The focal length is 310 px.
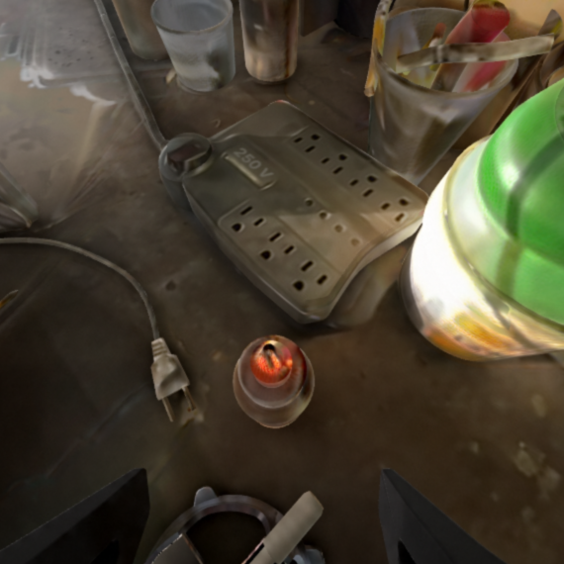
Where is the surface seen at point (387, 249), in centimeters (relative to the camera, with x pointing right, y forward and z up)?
(7.6, 22.0, 2.3)

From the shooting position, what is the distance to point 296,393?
110mm

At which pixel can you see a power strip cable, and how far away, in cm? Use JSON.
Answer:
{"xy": [154, 126], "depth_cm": 27.1}

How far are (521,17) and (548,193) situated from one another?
20.5 cm

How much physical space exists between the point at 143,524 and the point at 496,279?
13.9cm

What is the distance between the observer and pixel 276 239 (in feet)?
0.626

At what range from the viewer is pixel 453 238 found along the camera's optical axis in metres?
0.128

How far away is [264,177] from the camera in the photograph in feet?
0.698

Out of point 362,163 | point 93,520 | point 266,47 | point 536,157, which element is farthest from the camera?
point 266,47

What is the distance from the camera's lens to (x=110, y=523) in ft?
0.219

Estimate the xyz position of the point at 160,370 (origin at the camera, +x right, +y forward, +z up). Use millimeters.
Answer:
(-70, 183, -52)

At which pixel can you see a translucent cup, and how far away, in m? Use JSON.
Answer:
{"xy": [206, 65], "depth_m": 0.274}

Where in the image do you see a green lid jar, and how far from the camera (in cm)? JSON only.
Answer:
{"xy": [529, 340], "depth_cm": 13.1}

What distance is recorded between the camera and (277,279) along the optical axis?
180 mm

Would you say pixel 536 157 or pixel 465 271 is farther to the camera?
pixel 465 271

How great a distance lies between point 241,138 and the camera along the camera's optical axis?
0.755 feet

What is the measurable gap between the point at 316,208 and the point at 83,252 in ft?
0.538

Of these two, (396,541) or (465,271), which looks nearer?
(396,541)

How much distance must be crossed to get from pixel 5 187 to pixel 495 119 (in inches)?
13.99

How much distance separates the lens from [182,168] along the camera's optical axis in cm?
21.6
